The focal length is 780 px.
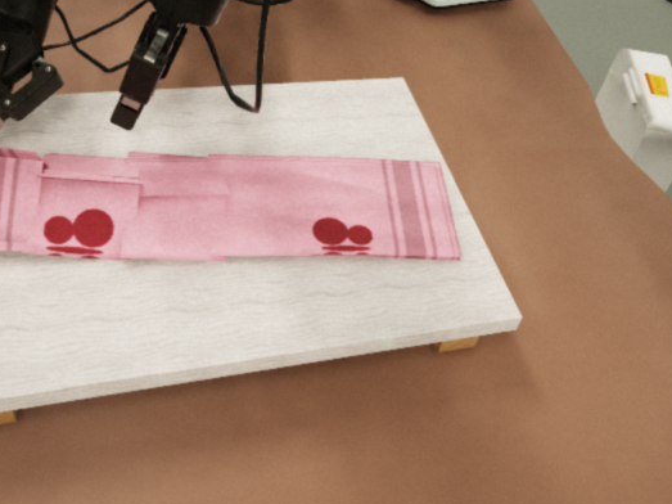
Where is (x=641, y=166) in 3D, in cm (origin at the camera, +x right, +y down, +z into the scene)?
(73.3, -20.5, 183.1)

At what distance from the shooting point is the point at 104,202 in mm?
700

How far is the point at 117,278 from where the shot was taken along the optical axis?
68.9 cm

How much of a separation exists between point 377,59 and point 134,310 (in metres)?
0.566

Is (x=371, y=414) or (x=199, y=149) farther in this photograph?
(x=199, y=149)

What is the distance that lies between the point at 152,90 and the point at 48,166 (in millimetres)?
126

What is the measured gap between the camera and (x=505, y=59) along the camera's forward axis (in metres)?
1.121

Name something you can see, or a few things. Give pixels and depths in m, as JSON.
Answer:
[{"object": "hand towel", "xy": [288, 215], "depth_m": 0.748}]

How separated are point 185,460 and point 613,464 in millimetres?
384

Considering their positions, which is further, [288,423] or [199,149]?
[199,149]

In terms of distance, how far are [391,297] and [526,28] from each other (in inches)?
25.88

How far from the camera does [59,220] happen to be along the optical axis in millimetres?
689

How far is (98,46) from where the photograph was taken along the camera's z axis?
1.011 m

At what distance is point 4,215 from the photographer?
2.223 ft

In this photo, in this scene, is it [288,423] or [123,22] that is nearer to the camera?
[288,423]

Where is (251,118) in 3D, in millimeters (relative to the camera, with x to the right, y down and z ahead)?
(-93, -146, 849)

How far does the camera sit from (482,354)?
0.778 meters

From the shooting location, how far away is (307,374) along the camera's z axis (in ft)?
2.418
